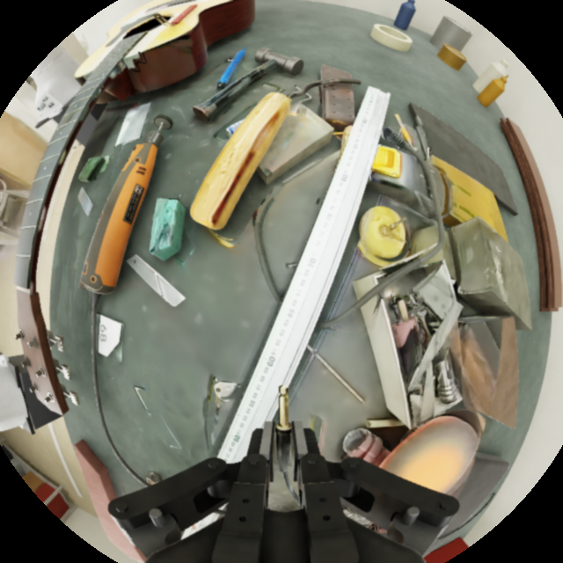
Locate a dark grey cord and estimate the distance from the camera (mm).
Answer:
[398,142], 209 mm

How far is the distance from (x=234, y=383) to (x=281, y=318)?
9.1 cm

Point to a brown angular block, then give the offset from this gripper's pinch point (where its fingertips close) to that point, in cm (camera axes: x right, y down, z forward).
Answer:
[485,343], offset (22.5, -2.9, 5.4)

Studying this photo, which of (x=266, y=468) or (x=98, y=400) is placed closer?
(x=266, y=468)

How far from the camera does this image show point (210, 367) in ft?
0.724

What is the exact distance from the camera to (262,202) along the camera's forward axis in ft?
0.776

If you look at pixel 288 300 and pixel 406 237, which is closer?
pixel 288 300

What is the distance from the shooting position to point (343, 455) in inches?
8.22

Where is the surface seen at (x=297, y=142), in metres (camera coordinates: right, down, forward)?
(0.018, -0.156, 0.218)

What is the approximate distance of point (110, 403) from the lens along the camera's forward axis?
0.212m

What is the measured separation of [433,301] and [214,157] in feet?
0.958

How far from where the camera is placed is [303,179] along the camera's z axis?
0.240m

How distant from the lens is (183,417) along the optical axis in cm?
21.4

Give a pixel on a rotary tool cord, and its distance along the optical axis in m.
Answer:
(130,470), 0.149 m

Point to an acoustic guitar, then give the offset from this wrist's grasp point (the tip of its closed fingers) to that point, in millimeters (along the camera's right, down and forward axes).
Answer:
(151, 69), offset (-195, -413, 69)

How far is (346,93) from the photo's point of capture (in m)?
0.235

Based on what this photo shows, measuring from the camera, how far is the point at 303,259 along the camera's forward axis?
0.209 m

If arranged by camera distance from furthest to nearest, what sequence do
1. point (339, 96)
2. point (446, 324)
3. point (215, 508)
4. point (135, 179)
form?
point (339, 96), point (135, 179), point (446, 324), point (215, 508)

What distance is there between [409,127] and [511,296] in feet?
0.939

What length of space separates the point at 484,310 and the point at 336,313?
22.0cm

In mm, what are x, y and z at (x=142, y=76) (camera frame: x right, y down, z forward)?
(-213, -315, 193)
